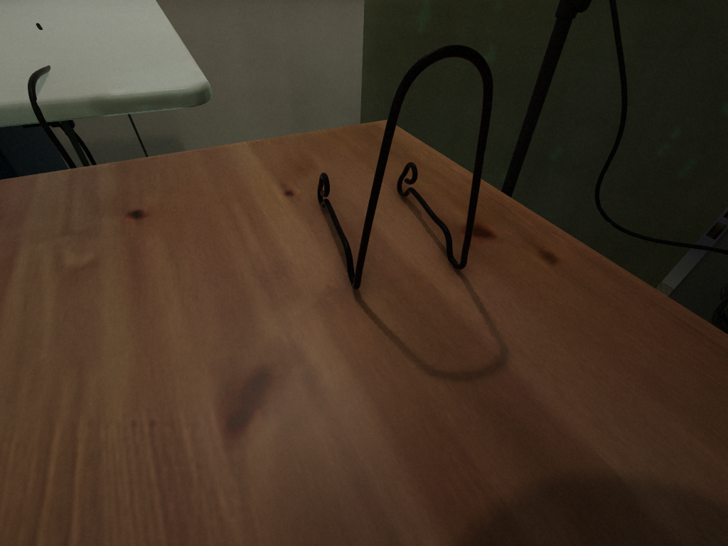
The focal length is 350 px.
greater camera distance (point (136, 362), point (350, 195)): point (350, 195)
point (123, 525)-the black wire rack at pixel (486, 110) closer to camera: point (123, 525)
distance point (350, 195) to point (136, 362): 0.205 metres
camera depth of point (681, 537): 0.136 metres
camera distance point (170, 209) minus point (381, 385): 0.108 metres
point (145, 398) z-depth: 0.168 metres
